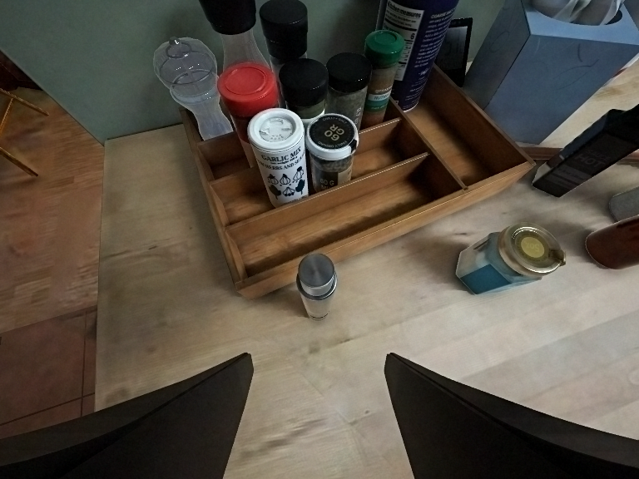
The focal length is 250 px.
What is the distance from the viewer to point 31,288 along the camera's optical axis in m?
1.205

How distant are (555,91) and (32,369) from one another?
1.863m

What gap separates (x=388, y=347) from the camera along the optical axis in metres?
0.257

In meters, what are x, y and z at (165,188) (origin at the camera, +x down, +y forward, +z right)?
(-0.070, 0.336, -0.209)

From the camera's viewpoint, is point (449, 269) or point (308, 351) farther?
point (449, 269)

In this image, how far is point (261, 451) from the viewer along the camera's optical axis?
0.223m

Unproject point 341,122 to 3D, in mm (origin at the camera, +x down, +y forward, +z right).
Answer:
(-120, 253, 23)

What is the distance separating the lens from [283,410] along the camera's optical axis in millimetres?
235

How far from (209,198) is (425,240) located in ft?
0.847

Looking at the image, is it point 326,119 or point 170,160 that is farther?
point 170,160

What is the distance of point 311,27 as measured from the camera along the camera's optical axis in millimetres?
330

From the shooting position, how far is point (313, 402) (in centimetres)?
23.8

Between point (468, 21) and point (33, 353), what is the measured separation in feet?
6.073

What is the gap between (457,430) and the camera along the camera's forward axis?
0.052 metres

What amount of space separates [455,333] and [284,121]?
0.902ft

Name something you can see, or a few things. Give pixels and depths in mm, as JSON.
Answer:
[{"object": "metal cylinder", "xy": [310, 279], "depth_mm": 129}, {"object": "white container", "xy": [279, 165], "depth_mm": 229}, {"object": "black bottle", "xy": [620, 128], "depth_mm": 243}]

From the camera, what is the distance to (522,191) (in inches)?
13.10
